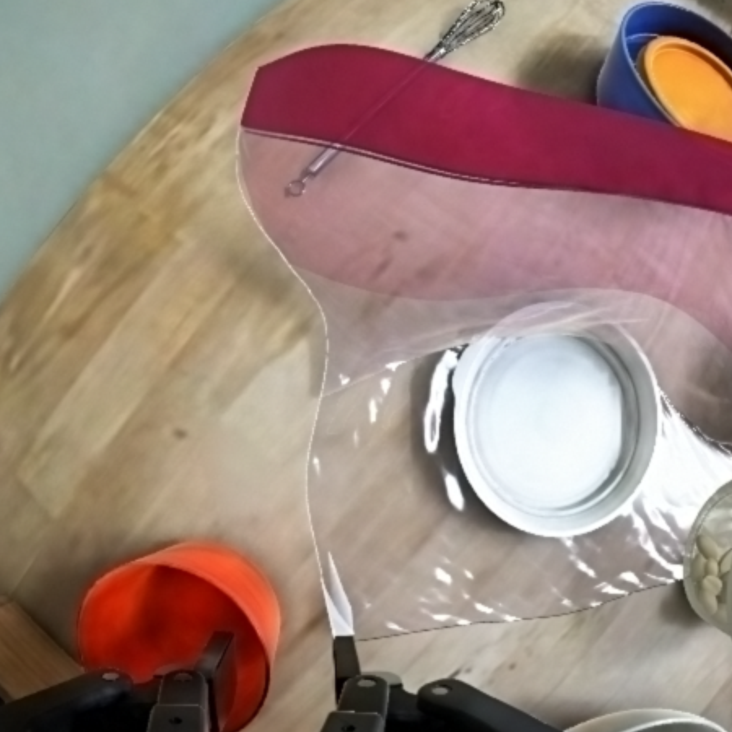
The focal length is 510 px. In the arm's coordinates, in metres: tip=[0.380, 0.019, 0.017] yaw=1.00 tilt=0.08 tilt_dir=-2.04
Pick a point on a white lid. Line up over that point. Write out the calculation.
White lid: at (562, 433)
Going straight down, the gripper lands at: (298, 615)
Error right in the picture: about 0.113 m
Error up in the picture: about 0.077 m
Picture right, in the arm's axes = (cos(yaw), sin(yaw)) = (cos(1.00), sin(1.00)) = (0.540, 0.841)
Picture up, in the arm's axes = (-sin(yaw), cos(yaw)) = (-0.841, 0.540)
Move = error right * picture right + error up * picture up = 0.113 * (0.540, 0.841) + 0.077 * (-0.841, 0.540) = (-0.004, 0.137) m
Goal = tip + move = (0.380, 0.019) + (-0.004, 0.137) = (0.376, 0.156) m
Length of the move = sqrt((-0.004)^2 + 0.137^2) = 0.137 m
Lined up before moving (within 0.02 m)? 0.137 >= 0.02, so no
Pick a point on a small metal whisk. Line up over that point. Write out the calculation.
Small metal whisk: at (433, 56)
Going straight down, the gripper lands at: (298, 615)
Error right in the picture: about 0.071 m
Error up in the picture: about 0.269 m
Picture right, in the arm's axes = (cos(yaw), sin(yaw)) = (cos(1.00), sin(1.00)) = (0.540, 0.841)
Picture up, in the arm's axes = (-sin(yaw), cos(yaw)) = (-0.841, 0.540)
Move = error right * picture right + error up * picture up = 0.071 * (0.540, 0.841) + 0.269 * (-0.841, 0.540) = (-0.188, 0.205) m
Goal = tip + move = (0.380, 0.019) + (-0.188, 0.205) = (0.192, 0.224) m
Length of the move = sqrt((-0.188)^2 + 0.205^2) = 0.278 m
Lined up before moving (within 0.02 m)? 0.278 >= 0.02, so no
